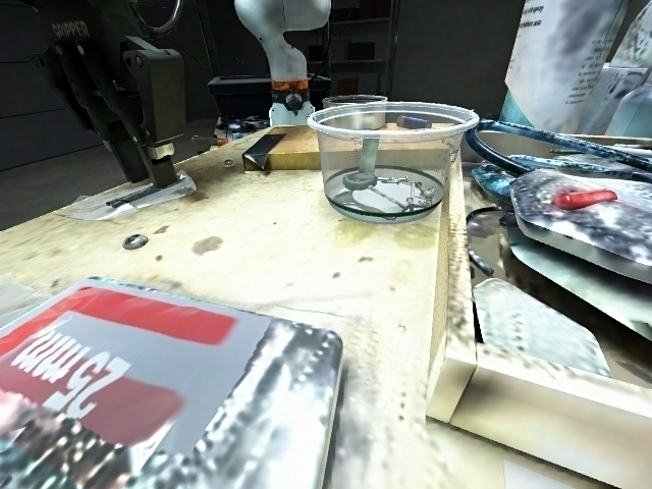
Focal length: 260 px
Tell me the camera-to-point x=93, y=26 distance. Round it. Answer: 17 centimetres
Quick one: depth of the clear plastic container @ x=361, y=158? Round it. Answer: 16 centimetres
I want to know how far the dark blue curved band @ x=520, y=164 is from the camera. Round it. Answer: 15 centimetres
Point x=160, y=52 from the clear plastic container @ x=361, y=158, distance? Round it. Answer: 15 centimetres
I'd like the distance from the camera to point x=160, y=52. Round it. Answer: 17 centimetres
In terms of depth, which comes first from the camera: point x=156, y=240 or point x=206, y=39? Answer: point x=156, y=240
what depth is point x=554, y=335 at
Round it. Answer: 9 centimetres
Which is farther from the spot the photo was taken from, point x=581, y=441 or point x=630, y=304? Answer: point x=630, y=304
